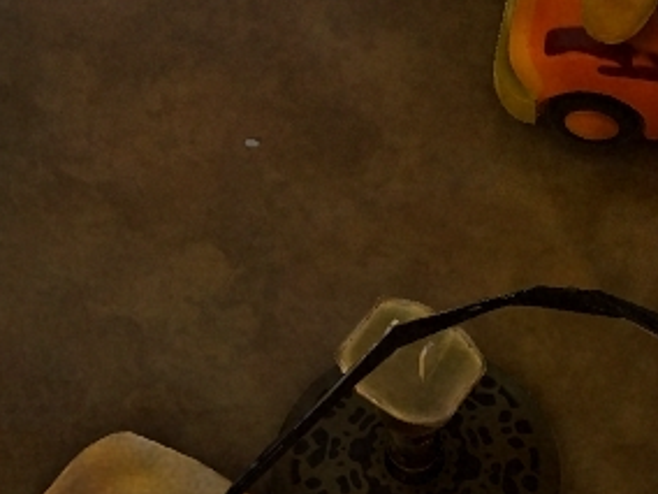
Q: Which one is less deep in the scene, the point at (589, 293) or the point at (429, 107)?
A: Comparing the point at (589, 293) and the point at (429, 107), the smaller distance from the camera belongs to the point at (589, 293).
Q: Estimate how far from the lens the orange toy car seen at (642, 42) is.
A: The distance between the lens and the orange toy car seen at (642, 42) is 80.0 centimetres.
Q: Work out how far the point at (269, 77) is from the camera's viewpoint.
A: From the look of it, the point at (269, 77) is 86.4 centimetres from the camera.
